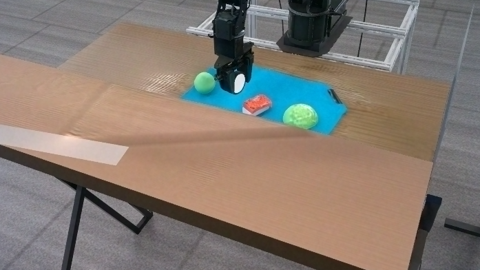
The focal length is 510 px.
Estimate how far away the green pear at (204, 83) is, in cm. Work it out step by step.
True size ≈ 4.2 cm
Edge pixels: (204, 72), (204, 93)
Apparent size = 93 − 72 = 21 px
Distance = focal length × true size ÷ apparent size = 510 × 4.2 ÷ 21 = 102.0 cm
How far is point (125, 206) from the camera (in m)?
1.799
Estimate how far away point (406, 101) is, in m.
0.985
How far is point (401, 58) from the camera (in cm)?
149.3
